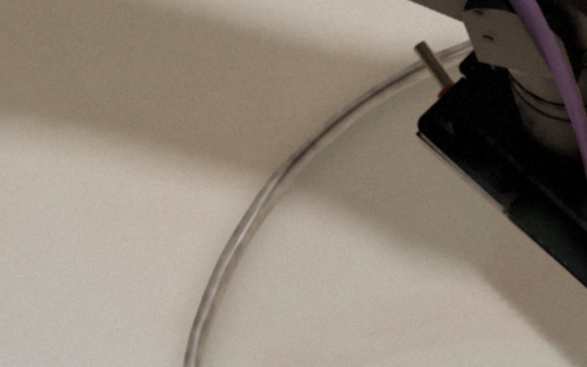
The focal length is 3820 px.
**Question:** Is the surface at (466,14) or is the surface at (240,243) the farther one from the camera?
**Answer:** The surface at (240,243), it's more distant.

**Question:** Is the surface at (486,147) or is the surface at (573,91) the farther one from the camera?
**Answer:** The surface at (486,147), it's more distant.

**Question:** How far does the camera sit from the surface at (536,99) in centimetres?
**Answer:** 134 cm from the camera.

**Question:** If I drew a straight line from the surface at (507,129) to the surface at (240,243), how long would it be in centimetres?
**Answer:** Around 18 cm.

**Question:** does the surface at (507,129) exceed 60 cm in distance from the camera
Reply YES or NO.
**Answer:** YES

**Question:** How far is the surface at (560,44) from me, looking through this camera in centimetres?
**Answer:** It's roughly 125 cm from the lens.

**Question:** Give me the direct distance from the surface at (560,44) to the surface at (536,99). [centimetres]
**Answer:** They're about 10 cm apart.

